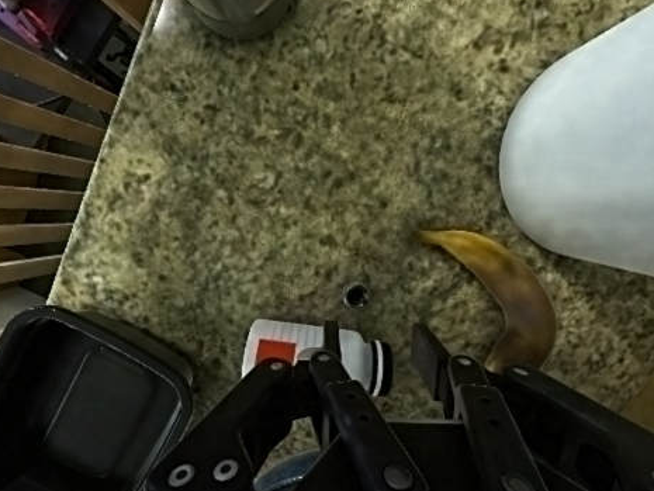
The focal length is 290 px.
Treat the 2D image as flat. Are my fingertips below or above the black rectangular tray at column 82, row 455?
Above.
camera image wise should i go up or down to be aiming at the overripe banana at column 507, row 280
Up.
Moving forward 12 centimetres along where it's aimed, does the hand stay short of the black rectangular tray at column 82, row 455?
No.
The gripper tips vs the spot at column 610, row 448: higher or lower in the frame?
Higher.
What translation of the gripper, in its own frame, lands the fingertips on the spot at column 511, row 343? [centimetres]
11.6 centimetres right, 3.4 centimetres down, 5.7 centimetres forward.
